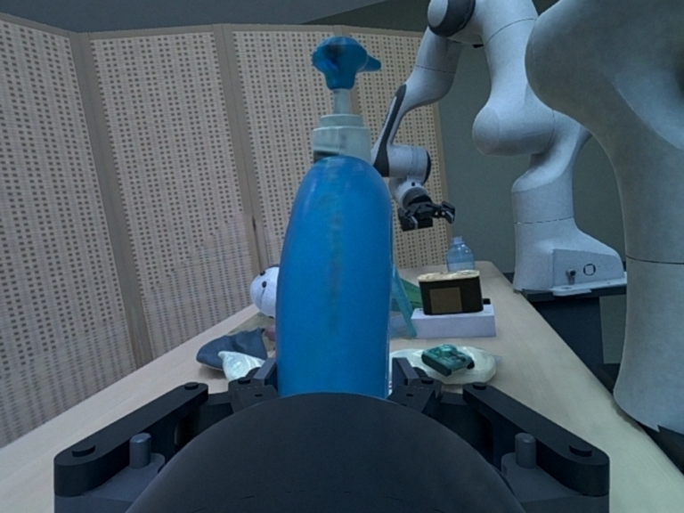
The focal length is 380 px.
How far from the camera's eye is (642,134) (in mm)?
301

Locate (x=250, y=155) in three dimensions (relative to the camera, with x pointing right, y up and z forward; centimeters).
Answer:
(-35.3, 39.1, 148.6)

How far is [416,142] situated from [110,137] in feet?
4.056

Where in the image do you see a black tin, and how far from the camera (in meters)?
(468,286), 0.607 meters

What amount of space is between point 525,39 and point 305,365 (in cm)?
83.6

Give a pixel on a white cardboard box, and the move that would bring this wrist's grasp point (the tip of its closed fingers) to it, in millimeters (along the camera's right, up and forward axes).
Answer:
(467,327), offset (199, -51, 415)

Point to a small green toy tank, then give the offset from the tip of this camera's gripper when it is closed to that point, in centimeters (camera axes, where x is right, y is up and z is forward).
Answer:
(435,356), offset (11.6, -6.0, 27.3)

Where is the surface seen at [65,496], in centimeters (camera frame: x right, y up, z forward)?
(-6.5, -5.6, 9.0)

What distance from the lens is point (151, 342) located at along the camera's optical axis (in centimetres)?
148.6

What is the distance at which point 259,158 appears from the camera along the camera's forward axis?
150.1cm

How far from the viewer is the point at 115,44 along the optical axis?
1.375 meters

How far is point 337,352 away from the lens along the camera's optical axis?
0.160 m

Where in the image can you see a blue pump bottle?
[338,191]

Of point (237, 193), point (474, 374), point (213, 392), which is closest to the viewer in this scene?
point (474, 374)

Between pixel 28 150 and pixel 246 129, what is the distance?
690 mm

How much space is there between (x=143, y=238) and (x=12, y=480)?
3.816 feet

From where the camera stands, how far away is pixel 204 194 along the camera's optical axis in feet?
4.821

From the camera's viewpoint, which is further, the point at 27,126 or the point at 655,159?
the point at 27,126

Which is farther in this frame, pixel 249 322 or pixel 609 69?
pixel 249 322

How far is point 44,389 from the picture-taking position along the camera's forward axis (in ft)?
3.985

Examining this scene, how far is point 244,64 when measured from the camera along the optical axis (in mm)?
1461
